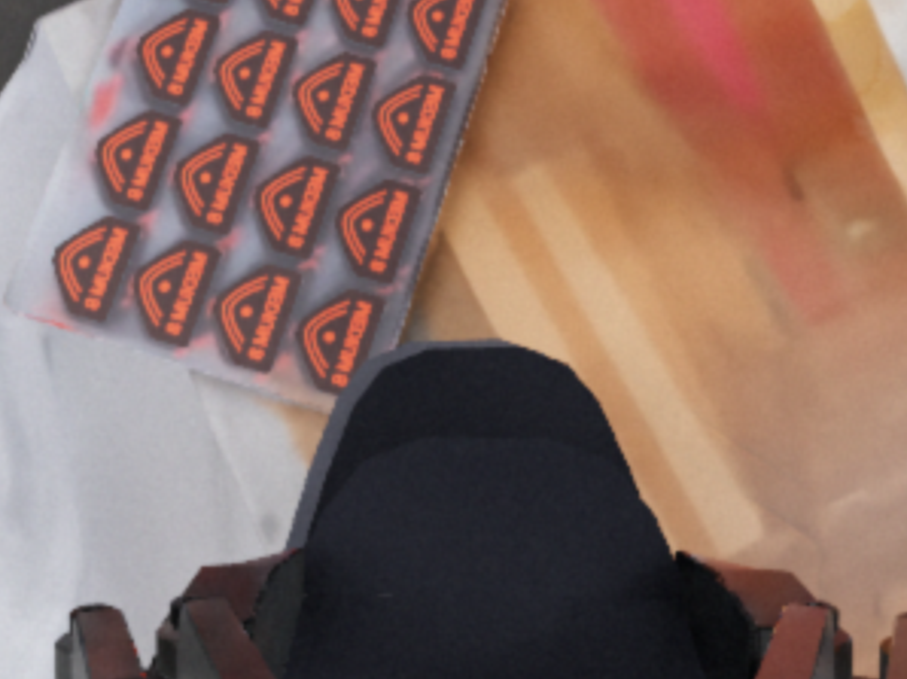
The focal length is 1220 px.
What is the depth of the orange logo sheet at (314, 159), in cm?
45.8
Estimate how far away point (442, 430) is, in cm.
31.1
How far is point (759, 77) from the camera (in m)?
0.459
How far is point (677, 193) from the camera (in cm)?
44.9
